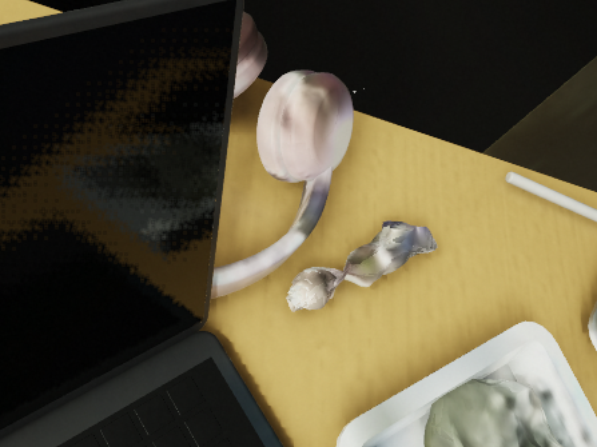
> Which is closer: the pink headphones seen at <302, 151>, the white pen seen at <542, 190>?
The pink headphones
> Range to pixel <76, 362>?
0.315 m
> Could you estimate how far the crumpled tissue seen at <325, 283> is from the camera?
0.412 m
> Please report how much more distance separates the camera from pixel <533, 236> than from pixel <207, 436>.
0.185 m
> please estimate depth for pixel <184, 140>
0.267 m
